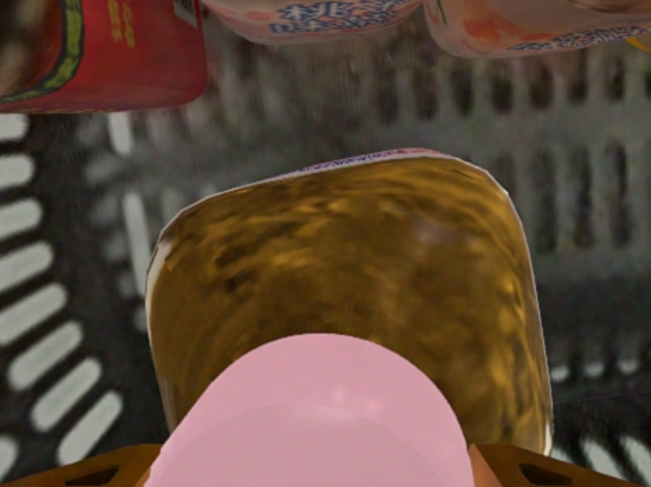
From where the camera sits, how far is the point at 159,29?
20.0cm

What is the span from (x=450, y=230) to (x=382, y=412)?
49 mm

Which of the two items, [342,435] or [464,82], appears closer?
[342,435]

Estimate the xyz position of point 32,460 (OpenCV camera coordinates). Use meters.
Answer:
(-0.095, 0.070, 0.221)

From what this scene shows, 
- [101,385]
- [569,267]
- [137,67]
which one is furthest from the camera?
[569,267]

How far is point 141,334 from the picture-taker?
0.305m

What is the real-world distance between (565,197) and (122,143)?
0.193 meters

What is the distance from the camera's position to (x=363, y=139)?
0.955 feet

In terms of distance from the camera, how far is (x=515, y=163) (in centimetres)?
29.3

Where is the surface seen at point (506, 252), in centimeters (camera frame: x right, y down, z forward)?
(3.2, 0.2, 11.8)

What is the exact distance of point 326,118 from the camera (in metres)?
0.289

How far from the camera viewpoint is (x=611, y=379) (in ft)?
1.025

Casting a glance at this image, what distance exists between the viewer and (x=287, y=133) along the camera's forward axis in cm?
29.0

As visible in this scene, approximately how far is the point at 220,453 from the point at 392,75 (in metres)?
0.236

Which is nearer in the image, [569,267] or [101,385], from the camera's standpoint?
[101,385]

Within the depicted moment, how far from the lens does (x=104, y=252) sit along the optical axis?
298 mm

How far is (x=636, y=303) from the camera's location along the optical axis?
0.305m

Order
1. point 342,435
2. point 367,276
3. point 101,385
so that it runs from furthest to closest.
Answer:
1. point 101,385
2. point 367,276
3. point 342,435

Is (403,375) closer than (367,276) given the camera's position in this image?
Yes

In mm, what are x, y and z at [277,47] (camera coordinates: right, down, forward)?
(-20, -81, 283)

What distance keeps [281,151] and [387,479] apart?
0.232 metres

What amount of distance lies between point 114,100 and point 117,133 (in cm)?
10.7

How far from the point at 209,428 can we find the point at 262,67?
9.15 inches
